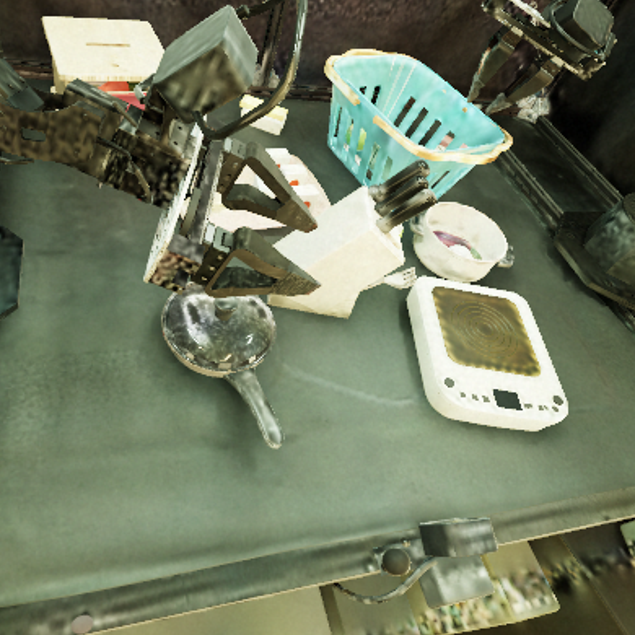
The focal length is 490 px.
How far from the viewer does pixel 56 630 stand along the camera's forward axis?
33.3cm

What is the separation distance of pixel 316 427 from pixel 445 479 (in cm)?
13.5

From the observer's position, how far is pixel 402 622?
90.6 centimetres

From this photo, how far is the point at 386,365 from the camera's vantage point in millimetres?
581

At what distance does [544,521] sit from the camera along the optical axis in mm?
528

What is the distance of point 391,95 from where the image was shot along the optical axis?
2.731 feet

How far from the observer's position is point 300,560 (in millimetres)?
422

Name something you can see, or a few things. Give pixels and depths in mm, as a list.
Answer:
- knife (394,220): 494 mm
- white toy induction cooker (484,354): 591 mm
- blue basket (472,124): 758 mm

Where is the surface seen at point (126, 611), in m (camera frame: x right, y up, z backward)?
(-0.145, -0.220, -0.355)

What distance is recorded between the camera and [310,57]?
85.8 cm

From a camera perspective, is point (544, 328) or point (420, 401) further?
point (544, 328)

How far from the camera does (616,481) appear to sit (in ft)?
1.930

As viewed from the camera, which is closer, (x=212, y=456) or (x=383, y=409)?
(x=212, y=456)

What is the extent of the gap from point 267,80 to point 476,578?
772 mm

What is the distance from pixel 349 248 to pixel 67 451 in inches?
12.97

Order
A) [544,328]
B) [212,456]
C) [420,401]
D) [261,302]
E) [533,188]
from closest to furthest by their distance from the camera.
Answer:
1. [212,456]
2. [261,302]
3. [420,401]
4. [544,328]
5. [533,188]

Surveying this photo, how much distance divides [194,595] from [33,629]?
4.59 inches

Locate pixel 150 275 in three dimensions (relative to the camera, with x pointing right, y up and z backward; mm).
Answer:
(-101, 25, -281)
